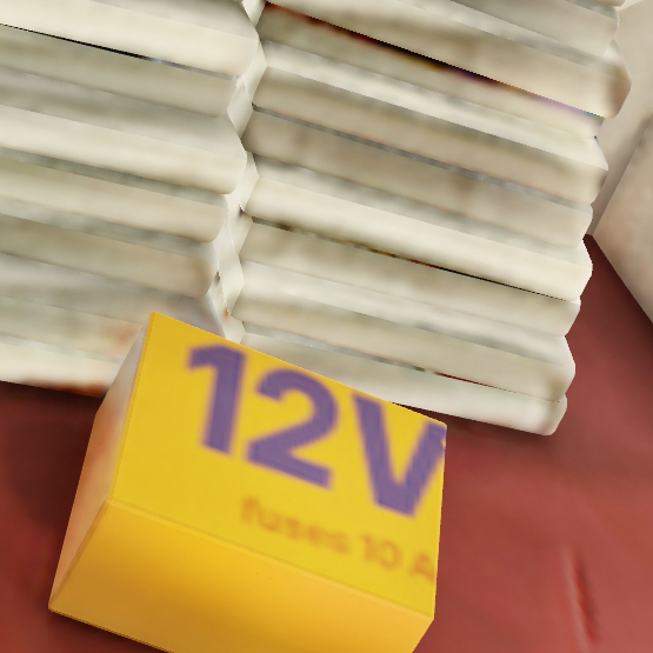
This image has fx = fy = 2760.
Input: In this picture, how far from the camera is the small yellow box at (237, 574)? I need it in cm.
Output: about 46.7cm
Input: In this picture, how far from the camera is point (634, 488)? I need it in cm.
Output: about 58.7cm
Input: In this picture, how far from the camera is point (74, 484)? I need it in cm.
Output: about 50.4cm
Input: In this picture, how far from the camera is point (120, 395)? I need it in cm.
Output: about 49.5cm
